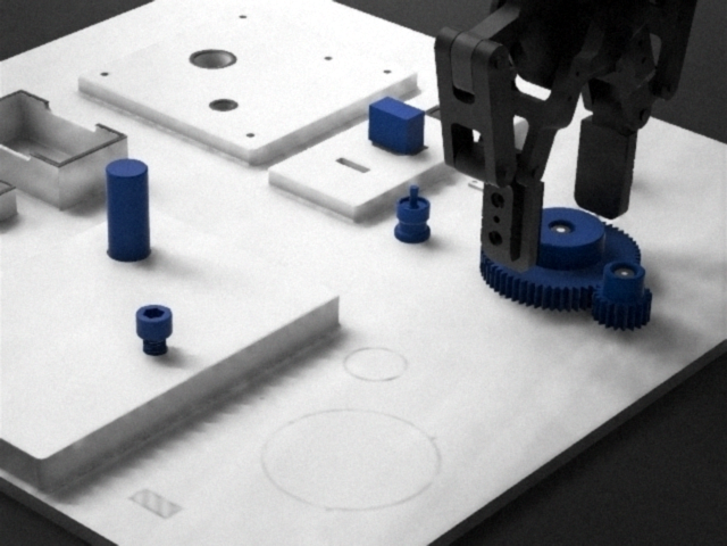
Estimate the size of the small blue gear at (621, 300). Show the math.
Real size ≈ 2.5 cm
Opposite edges: (619, 327), (625, 260)
Size in the image = sqrt((625 - 619)^2 + (327 - 260)^2) = 67 px
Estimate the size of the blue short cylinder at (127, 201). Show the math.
Real size ≈ 4.0 cm
Opposite edges: (126, 158), (129, 262)
Size in the image = sqrt((129 - 126)^2 + (262 - 158)^2) = 104 px
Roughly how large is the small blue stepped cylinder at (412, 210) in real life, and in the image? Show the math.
Real size ≈ 2.3 cm
Opposite edges: (412, 185), (412, 243)
Size in the image = 243 - 185 = 58 px
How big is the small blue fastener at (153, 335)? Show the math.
Real size ≈ 1.8 cm
Opposite edges: (153, 304), (153, 356)
Size in the image = 356 - 304 = 52 px
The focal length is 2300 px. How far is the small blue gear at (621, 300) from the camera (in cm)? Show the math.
Distance = focal length * real size / size in the image = 2300 * 2.5 / 67 = 85.8 cm
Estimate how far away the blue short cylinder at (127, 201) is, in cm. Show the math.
Distance = focal length * real size / size in the image = 2300 * 4.0 / 104 = 88.5 cm
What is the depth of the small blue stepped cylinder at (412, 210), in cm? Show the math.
Distance = focal length * real size / size in the image = 2300 * 2.3 / 58 = 91.2 cm
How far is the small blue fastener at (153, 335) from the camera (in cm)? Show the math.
Distance = focal length * real size / size in the image = 2300 * 1.8 / 52 = 79.6 cm
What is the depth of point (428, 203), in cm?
91.9
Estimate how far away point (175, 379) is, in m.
0.802
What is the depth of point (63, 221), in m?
0.930
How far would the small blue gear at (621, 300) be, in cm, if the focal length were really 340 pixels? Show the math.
Distance = focal length * real size / size in the image = 340 * 2.5 / 67 = 12.7 cm
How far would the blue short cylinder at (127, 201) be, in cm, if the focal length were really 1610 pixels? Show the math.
Distance = focal length * real size / size in the image = 1610 * 4.0 / 104 = 61.9 cm
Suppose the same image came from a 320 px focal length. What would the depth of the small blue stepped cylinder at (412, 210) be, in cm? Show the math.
Distance = focal length * real size / size in the image = 320 * 2.3 / 58 = 12.7 cm
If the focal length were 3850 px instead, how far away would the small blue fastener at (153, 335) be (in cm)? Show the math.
Distance = focal length * real size / size in the image = 3850 * 1.8 / 52 = 133.3 cm
